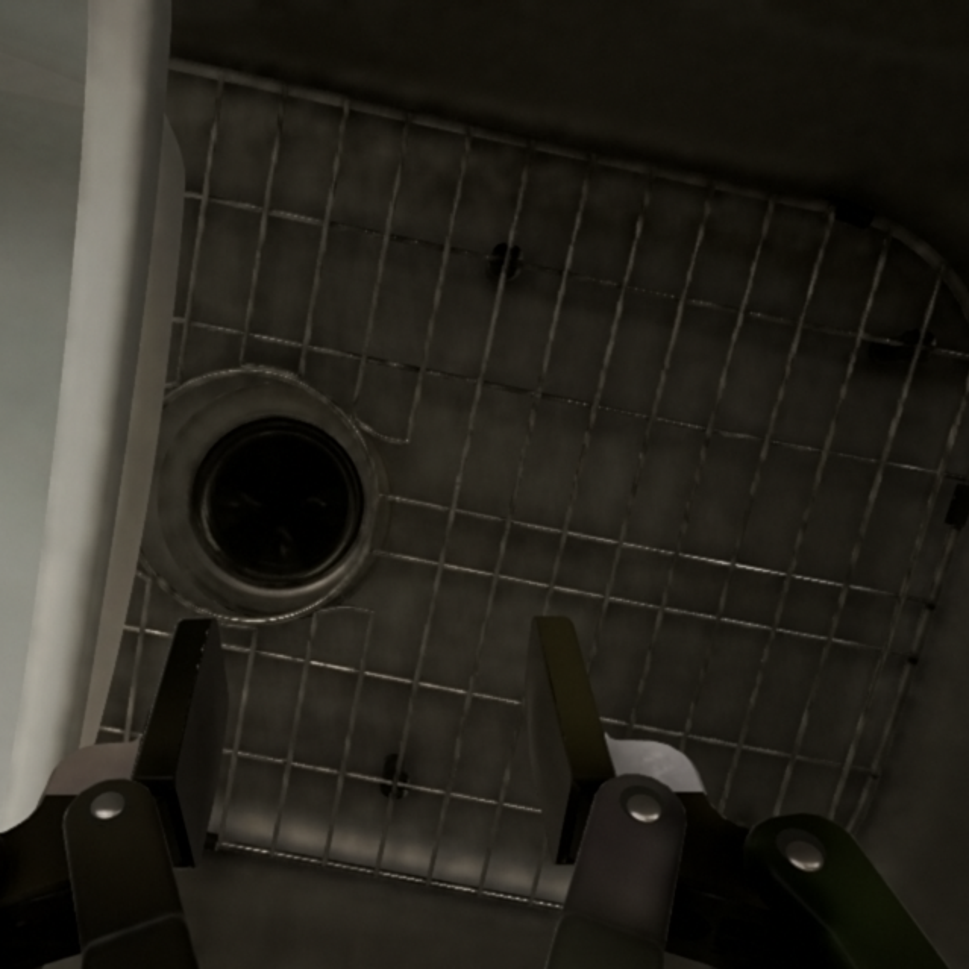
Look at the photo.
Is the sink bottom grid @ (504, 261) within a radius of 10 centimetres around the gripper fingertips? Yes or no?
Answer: No.
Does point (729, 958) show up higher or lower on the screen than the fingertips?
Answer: Lower.
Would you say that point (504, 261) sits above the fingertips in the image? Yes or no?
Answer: Yes.
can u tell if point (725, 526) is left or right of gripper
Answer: Right.
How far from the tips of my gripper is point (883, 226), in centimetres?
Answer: Roughly 35.2 centimetres.
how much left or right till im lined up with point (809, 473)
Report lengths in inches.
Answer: Right 8.3 inches.
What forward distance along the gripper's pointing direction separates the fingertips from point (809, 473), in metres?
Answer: Roughly 0.254 metres.
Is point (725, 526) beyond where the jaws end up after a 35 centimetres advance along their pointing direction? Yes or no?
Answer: No.
